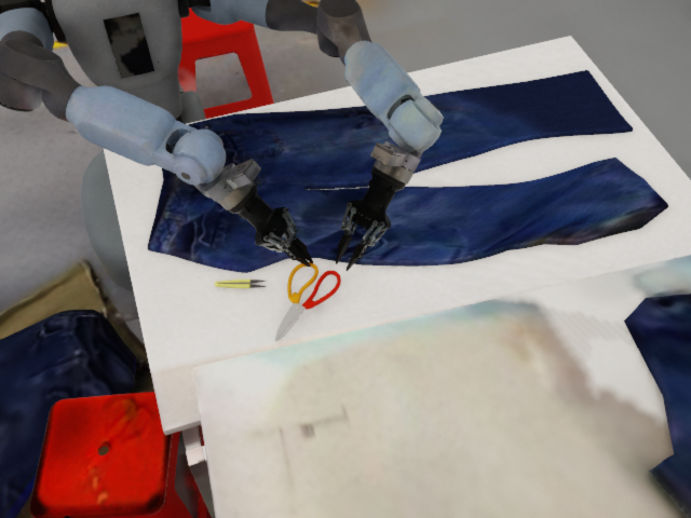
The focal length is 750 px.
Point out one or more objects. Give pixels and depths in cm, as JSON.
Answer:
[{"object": "dark blue cloth", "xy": [126, 381], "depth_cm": 209.0}]

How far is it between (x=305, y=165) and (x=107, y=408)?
69.6 cm

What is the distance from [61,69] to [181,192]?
0.380 m

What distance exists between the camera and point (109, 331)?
220.8cm

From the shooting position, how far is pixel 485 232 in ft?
5.155

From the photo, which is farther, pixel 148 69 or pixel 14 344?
pixel 14 344

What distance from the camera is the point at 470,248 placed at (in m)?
1.546

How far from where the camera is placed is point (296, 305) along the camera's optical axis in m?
1.435

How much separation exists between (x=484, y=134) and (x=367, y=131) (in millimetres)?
271

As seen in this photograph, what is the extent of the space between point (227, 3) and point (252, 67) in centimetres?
89.7

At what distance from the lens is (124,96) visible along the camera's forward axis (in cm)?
136.6

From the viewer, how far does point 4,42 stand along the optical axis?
1339 millimetres

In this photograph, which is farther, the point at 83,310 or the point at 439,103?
the point at 83,310

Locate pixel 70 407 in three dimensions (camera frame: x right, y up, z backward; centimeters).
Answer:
(-60.9, -32.9, -165.9)

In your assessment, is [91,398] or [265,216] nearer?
[265,216]

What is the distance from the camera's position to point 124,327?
2.314 metres

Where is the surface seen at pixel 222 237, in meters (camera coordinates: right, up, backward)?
(-0.256, 0.044, -1.566)

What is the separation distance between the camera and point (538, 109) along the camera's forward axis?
1.791 metres
